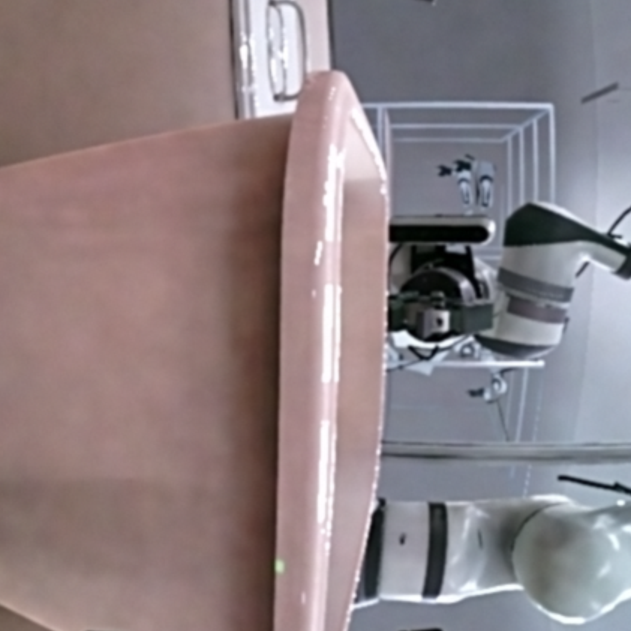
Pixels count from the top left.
how far away is the pink bin at 183,493 from the camera in this shot
Give it in centimetres. No need to be exact. Answer in JSON.
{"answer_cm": 16}
The spot at pixel 32,57 is how far from the camera, in centimetres? No need to be exact. Answer in JSON.
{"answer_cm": 22}
Need to know how much deeper the spot at pixel 316,56 is than the spot at pixel 216,11. Give it in centimetres. No need to be exact. Answer in JSON.
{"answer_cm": 53}
